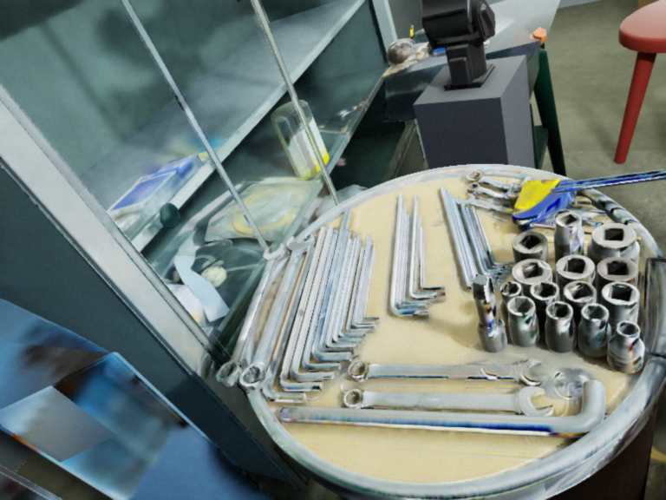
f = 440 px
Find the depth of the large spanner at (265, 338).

45 cm

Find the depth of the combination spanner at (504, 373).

34 cm

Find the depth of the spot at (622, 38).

117 cm

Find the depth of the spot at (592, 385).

30 cm

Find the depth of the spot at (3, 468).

45 cm

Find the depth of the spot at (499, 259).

44 cm

